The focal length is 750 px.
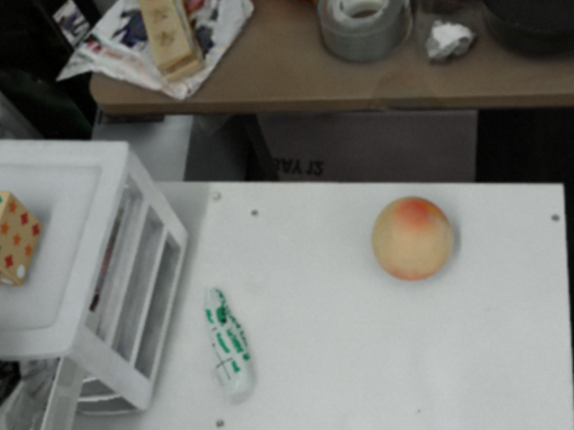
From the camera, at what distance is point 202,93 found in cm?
99.2

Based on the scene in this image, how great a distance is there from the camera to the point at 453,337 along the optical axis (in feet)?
2.275

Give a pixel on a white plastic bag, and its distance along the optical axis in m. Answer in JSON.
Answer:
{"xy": [241, 378], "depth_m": 0.689}

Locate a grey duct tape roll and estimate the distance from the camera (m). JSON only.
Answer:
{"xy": [371, 43], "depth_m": 0.938}

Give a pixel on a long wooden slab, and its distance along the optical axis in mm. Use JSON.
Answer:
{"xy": [168, 37], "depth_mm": 997}

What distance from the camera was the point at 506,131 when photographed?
1775mm

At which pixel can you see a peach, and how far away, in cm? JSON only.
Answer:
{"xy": [426, 233], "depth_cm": 67.2}

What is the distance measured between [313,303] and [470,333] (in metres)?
0.149

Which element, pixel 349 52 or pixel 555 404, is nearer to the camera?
pixel 555 404

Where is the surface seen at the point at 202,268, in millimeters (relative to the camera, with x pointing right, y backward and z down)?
(-89, -777, 56)

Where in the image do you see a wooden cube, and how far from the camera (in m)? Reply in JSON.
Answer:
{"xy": [7, 231], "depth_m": 0.577}

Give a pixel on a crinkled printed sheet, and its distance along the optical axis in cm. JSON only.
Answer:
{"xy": [221, 15], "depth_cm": 105.2}

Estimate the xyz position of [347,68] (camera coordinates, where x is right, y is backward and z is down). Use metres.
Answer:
(0.076, -0.965, -0.187)

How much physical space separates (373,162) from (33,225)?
999 millimetres

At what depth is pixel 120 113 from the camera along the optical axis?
1031 millimetres

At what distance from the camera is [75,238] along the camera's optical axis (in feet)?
2.026

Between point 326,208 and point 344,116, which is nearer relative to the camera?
point 326,208

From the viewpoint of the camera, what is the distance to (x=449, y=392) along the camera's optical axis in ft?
2.199

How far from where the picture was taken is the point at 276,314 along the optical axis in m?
0.737

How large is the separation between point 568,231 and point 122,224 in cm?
120.4

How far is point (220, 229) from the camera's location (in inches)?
31.34

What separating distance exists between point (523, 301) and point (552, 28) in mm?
396

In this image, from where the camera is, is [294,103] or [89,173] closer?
[89,173]
